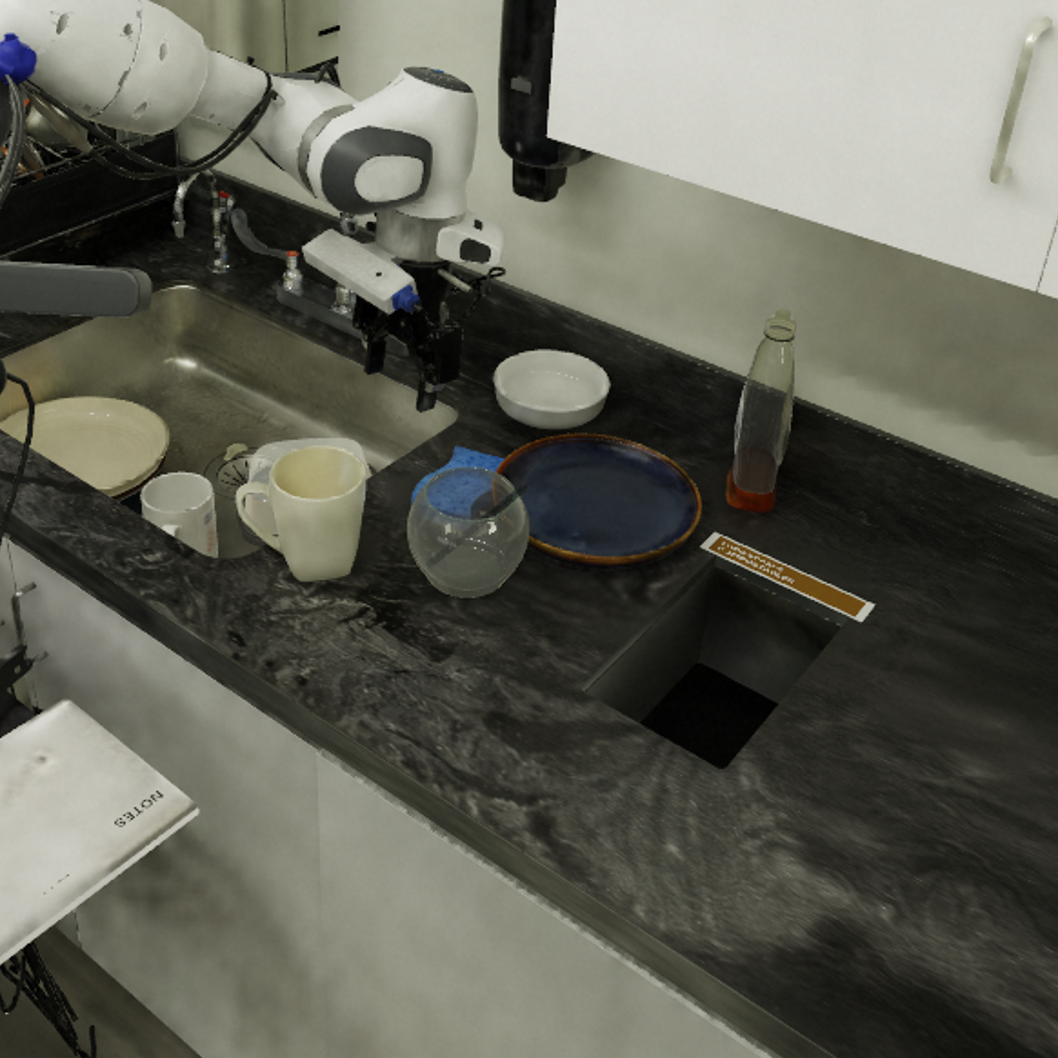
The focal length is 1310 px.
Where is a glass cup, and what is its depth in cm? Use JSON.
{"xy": [433, 538], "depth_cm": 124.2}
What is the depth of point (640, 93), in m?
1.034
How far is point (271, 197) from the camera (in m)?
1.845
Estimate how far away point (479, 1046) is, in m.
1.208
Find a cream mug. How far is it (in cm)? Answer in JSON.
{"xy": [328, 542], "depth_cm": 126.5}
